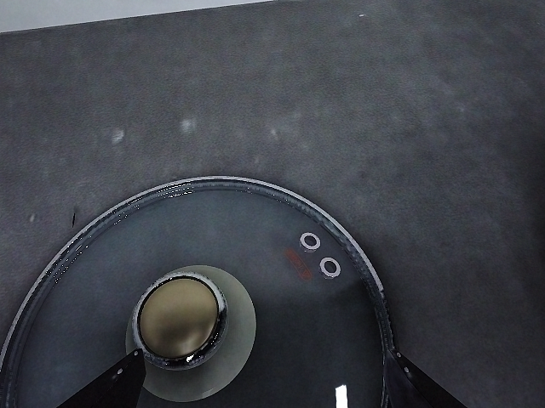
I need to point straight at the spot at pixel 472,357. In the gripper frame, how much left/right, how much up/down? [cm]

Right 12.4 cm / down 7.1 cm

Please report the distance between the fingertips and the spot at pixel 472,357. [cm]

16.5 cm

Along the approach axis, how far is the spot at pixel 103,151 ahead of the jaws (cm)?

20.6 cm

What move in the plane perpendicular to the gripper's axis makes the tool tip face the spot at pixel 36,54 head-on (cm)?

Left 25.9 cm / up 13.3 cm

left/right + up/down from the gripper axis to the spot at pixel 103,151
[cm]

Left 14.7 cm / up 3.9 cm

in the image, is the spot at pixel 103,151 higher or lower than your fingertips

Higher

